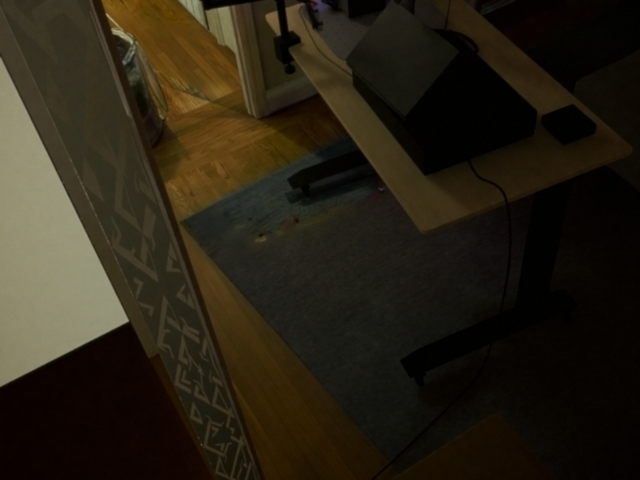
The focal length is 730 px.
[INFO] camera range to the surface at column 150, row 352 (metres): 2.73
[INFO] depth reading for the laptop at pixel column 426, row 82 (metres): 2.02
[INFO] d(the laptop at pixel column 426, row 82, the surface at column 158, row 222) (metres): 1.03
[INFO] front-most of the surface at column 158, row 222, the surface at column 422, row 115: surface at column 158, row 222
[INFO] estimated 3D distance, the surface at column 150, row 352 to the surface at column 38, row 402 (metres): 0.43
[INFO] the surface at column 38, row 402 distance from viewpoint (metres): 2.66
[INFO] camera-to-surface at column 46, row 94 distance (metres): 1.01
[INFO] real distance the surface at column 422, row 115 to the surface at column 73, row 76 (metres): 1.23
